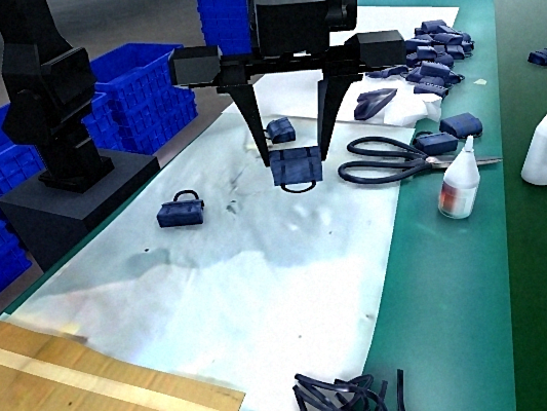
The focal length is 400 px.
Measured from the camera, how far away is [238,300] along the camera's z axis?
34.1cm

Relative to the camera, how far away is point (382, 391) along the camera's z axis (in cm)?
26.0

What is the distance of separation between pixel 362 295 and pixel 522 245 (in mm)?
160

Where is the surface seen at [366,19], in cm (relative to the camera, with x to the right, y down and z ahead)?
(23.9, -47.6, 101.3)

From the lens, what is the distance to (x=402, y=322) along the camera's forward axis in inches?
12.06

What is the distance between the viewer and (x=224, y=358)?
0.299 metres

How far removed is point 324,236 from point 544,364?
0.200 metres

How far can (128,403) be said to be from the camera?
10.99 inches

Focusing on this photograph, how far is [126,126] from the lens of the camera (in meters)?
1.944

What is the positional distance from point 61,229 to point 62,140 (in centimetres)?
10.6

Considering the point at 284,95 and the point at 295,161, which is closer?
the point at 295,161

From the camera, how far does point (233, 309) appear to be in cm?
33.4

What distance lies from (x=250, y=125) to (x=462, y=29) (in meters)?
0.768

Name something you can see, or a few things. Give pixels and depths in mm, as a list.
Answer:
- purse [309, 159]: 335 mm
- black-handled scissors [413, 165]: 456 mm

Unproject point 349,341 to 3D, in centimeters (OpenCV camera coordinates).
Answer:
(5.7, 10.2, 29.8)

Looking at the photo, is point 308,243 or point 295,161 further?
point 308,243

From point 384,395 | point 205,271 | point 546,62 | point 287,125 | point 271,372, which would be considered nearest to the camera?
point 384,395

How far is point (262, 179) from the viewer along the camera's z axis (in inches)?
18.98
